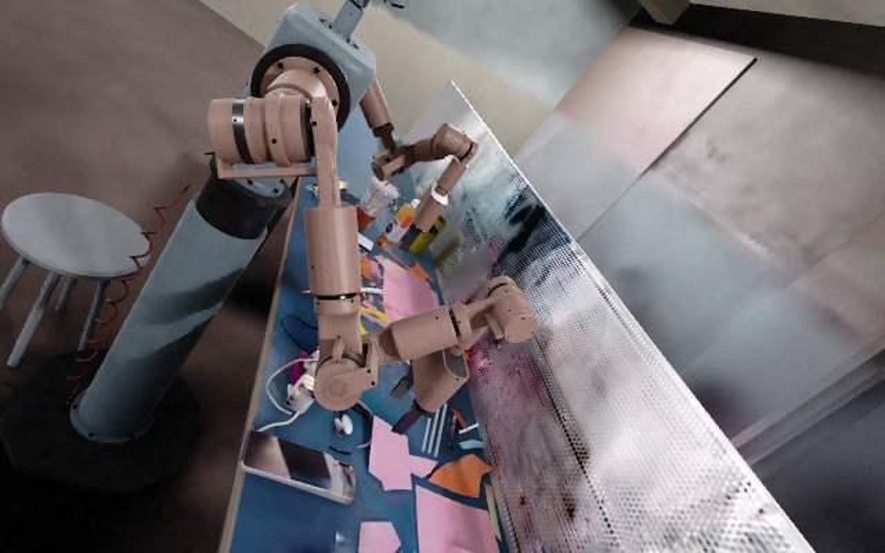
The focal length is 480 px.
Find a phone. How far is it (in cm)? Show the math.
Position in the image: (278, 452)
Opposite edges: (243, 448), (331, 474)
Span in pixels = sqrt((331 - 243)^2 + (474 - 448)^2) = 92 px
True span ≈ 15.8 cm
Distance = focal length * true span / span in pixels = 480 * 15.8 / 92 = 82.4 cm
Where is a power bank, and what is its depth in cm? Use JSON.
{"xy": [346, 490], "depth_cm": 83.6}
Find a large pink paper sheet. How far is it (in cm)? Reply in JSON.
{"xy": [403, 292], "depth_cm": 156.2}
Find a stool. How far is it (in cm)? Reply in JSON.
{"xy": [40, 224], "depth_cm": 123.0}
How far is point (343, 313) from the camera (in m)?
0.662
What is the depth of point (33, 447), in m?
1.206
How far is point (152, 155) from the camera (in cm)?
254.6
